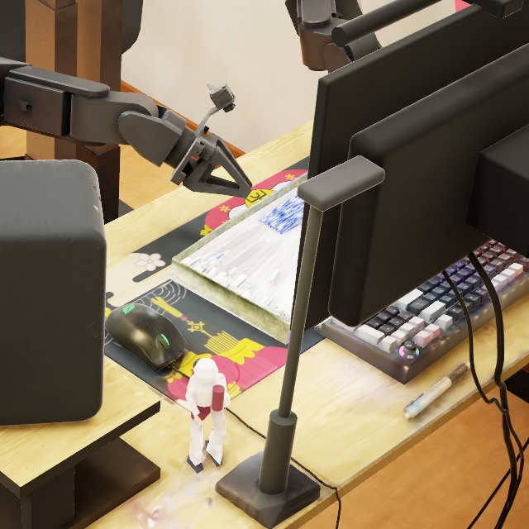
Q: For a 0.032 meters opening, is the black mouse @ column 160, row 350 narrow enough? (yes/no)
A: no
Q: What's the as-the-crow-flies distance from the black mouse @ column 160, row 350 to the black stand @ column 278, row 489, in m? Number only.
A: 0.27
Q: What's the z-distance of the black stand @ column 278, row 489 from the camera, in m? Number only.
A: 1.81
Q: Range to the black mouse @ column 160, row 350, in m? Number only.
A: 1.99
